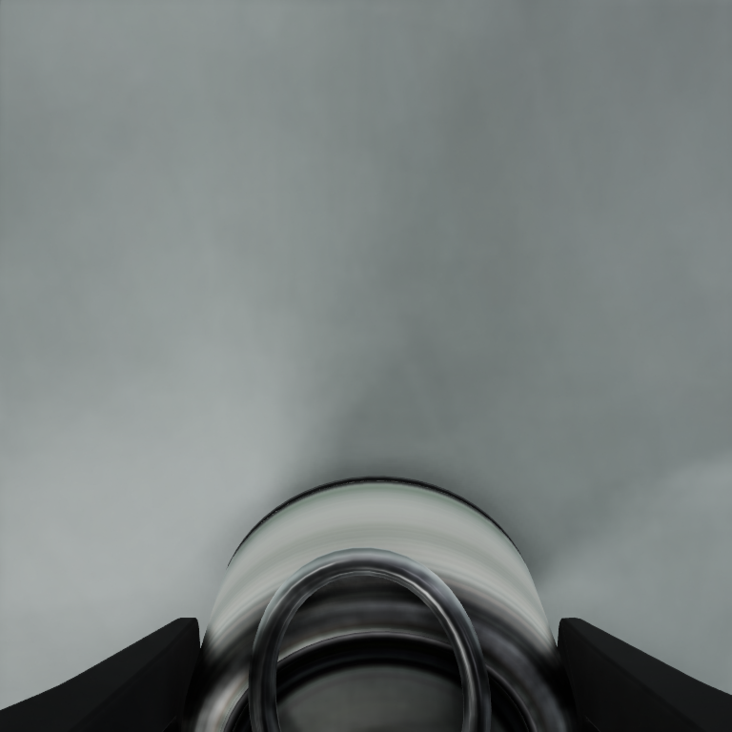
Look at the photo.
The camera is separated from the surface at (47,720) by 3.0 inches.
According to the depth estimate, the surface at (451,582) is 3.9 inches from the camera.
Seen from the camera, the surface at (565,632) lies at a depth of 4.5 inches.
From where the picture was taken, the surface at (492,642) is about 3.9 inches away.
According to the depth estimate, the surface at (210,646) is 4.1 inches from the camera.
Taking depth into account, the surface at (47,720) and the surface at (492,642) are 1.9 inches apart.
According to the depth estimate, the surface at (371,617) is 3.8 inches from the camera.
